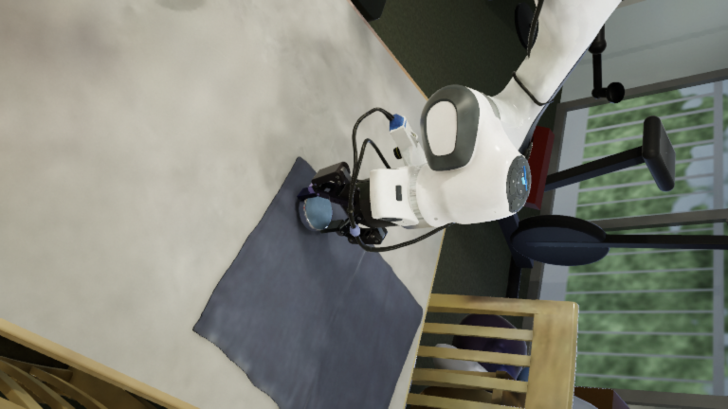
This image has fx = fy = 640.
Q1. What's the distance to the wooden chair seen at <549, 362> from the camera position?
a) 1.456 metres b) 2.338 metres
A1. a

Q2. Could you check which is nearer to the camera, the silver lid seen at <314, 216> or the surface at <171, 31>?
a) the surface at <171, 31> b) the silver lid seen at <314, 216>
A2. a

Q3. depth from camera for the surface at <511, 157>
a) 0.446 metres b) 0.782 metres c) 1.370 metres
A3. b

